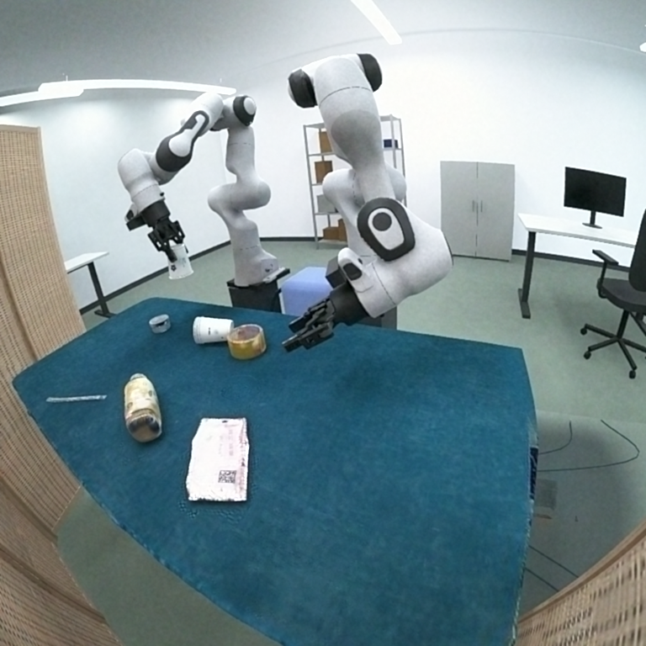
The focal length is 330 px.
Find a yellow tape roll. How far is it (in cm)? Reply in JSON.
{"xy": [253, 342], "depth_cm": 75.9}
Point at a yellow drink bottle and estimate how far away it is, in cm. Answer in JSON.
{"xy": [149, 422], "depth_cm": 51.9}
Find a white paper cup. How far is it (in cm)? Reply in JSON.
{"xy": [208, 331], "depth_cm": 82.1}
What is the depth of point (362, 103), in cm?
48.0
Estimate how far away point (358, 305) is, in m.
0.549
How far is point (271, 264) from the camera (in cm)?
126.5
